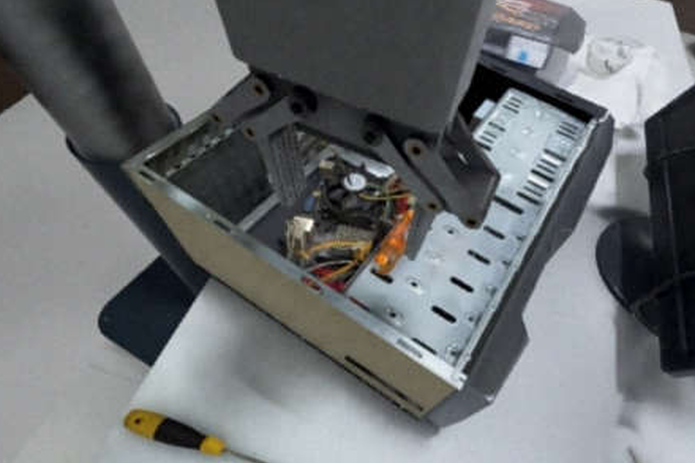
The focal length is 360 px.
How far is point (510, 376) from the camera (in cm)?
46.1
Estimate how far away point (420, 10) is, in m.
0.100
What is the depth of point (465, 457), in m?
0.409
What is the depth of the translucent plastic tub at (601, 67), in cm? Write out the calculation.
True size ≈ 10.2 cm
Edges: (586, 56), (633, 56)
Size in the image = 633 - 586 = 47 px
Distance from the camera = focal length × true size / size in the image = 360 × 10.2 / 47 = 78.1 cm
